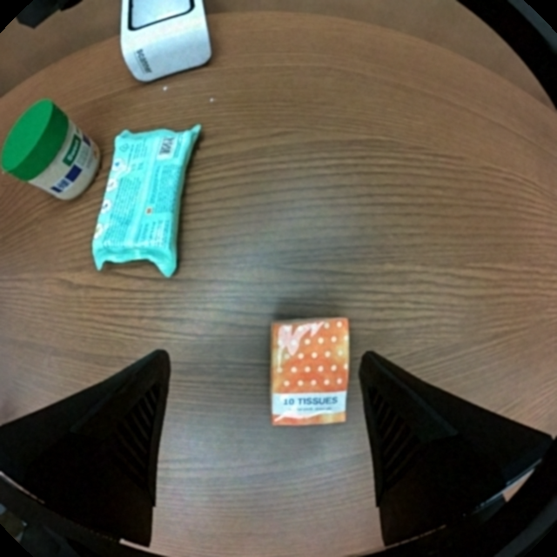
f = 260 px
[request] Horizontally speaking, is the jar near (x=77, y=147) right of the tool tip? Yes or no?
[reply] No
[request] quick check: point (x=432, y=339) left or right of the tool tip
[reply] Right
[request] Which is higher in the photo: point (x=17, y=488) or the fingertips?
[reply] The fingertips
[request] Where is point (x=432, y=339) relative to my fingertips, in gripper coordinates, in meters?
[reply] Right by 0.141 m, down by 0.056 m, forward by 0.069 m
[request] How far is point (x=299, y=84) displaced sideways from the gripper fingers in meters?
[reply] Right by 0.034 m
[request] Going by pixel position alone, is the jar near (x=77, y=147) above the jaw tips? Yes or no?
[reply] Yes
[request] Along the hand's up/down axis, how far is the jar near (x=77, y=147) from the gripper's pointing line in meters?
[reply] Up by 0.109 m
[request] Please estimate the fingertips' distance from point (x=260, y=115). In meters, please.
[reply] About 0.207 m
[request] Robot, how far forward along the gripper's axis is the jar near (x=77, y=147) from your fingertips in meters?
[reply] About 0.111 m
